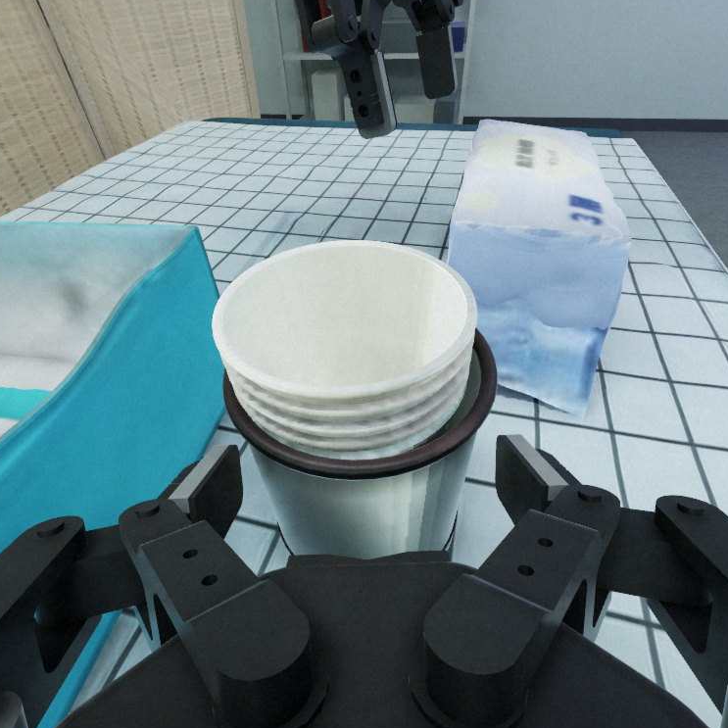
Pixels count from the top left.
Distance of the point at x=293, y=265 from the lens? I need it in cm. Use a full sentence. From where the picture was taken, the point at x=293, y=265 is about 14.5cm away.
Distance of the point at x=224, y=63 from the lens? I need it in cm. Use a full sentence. From where the picture was taken, the point at x=224, y=63 is about 112.2cm away.
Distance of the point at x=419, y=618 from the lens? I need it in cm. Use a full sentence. From where the picture was taken, the point at x=419, y=618 is about 6.7cm away.
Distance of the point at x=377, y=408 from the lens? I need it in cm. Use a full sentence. From where the picture was taken, the point at x=377, y=408 is about 9.9cm away.
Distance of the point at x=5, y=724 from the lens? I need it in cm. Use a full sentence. From where the picture was taken, the point at x=5, y=724 is about 6.0cm away.
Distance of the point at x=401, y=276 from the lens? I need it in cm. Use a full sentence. From where the picture was taken, the point at x=401, y=276 is about 14.8cm away.
